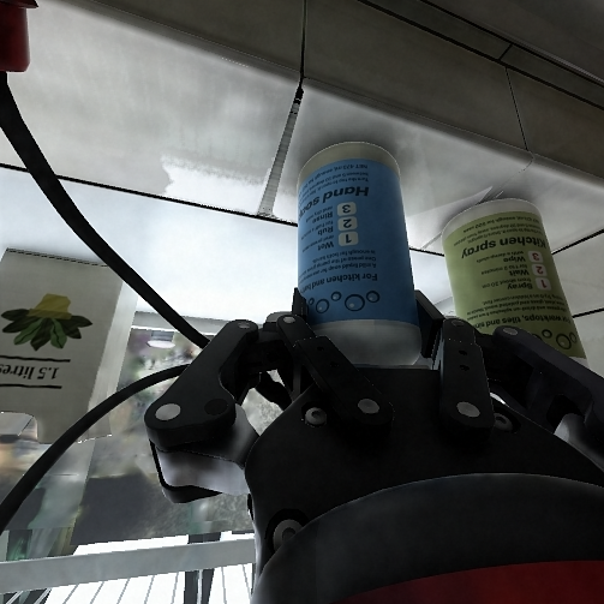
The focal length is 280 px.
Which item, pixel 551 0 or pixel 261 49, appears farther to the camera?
pixel 551 0

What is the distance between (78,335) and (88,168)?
0.170 metres

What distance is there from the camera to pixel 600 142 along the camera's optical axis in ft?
0.691

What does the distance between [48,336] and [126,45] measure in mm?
264

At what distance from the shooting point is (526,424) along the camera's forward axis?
75mm

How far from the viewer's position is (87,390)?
0.265 meters

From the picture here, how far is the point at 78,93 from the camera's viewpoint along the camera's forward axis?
14.3 centimetres

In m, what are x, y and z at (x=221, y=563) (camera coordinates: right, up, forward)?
(-0.097, -0.316, 0.343)

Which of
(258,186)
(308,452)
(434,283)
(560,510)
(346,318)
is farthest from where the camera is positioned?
(434,283)

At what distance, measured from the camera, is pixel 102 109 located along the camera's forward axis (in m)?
0.151

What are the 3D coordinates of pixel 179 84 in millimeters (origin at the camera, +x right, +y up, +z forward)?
(-60, 107, 139)

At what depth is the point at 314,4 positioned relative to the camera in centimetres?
15.6

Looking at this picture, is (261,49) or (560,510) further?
(261,49)

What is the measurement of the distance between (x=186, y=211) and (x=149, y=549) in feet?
1.254

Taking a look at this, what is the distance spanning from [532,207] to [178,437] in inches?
9.81

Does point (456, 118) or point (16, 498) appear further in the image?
point (456, 118)

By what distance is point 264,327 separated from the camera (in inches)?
4.86

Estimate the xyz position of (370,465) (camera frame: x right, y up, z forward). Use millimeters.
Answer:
(15, -37, 64)

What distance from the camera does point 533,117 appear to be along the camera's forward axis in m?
0.192

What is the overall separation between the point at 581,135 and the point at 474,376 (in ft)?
0.798

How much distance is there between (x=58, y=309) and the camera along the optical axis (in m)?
0.279

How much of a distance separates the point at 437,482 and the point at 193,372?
68 millimetres

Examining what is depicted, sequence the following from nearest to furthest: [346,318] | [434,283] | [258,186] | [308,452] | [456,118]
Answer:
[308,452] → [346,318] → [456,118] → [258,186] → [434,283]
